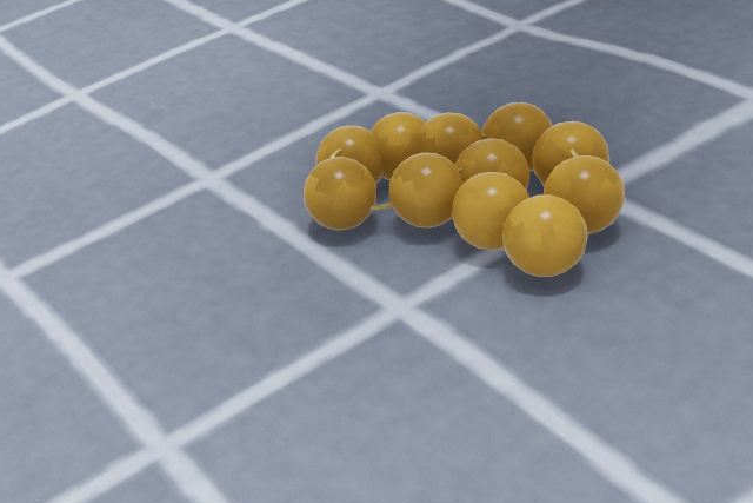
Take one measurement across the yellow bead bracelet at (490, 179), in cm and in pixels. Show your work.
Actual size ≈ 4.7 cm
Endpoints: (321, 141), (621, 210)
Size in the image = √((621 − 321)² + (210 − 141)²) = 308 px
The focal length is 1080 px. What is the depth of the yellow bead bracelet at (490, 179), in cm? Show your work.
Distance = focal length × actual size / size in the image = 1080 × 4.7 / 308 = 16.5 cm
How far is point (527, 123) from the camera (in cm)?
16.4
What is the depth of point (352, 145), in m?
0.168
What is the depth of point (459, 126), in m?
0.166
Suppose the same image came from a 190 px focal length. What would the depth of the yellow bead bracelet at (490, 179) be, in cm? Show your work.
Distance = focal length × actual size / size in the image = 190 × 4.7 / 308 = 2.9 cm
